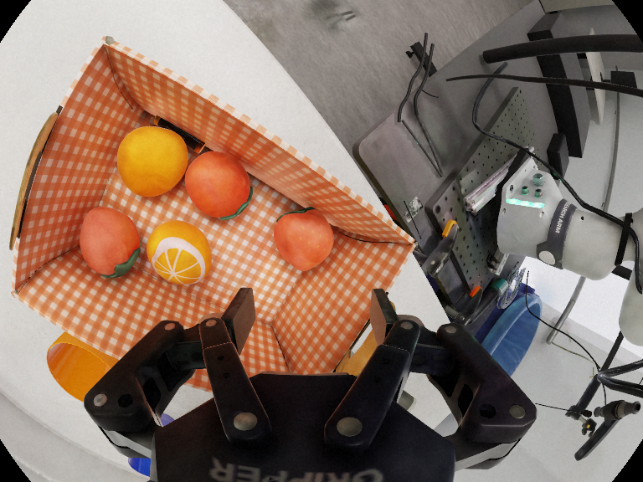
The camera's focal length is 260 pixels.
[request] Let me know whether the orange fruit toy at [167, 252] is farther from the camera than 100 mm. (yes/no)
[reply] yes
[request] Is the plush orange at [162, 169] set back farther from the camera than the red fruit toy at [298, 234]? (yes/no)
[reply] no
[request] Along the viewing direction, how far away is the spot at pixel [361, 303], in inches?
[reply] Looks like 8.1 in.
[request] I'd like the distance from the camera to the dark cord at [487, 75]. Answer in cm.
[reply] Roughly 18.8 cm.
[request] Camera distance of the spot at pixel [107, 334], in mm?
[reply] Its depth is about 130 mm.
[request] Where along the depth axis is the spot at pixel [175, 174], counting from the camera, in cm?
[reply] 16.3 cm from the camera.
